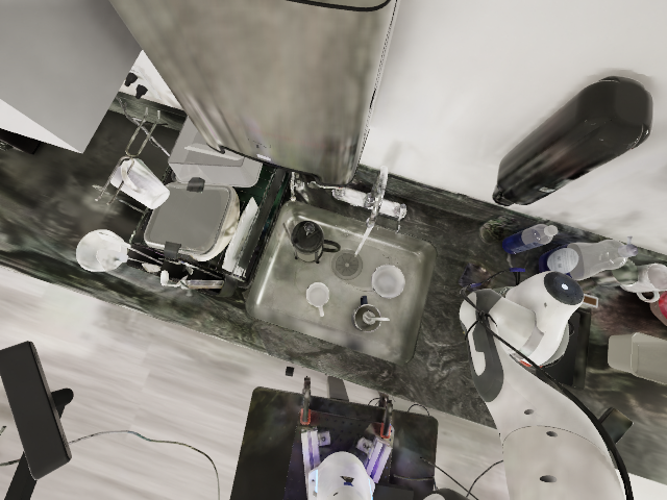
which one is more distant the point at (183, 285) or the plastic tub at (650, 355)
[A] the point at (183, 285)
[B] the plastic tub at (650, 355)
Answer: [B] the plastic tub at (650, 355)
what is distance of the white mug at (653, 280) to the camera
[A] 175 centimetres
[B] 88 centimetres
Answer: [B] 88 centimetres
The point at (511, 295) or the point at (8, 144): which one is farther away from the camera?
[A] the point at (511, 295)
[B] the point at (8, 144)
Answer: [B] the point at (8, 144)
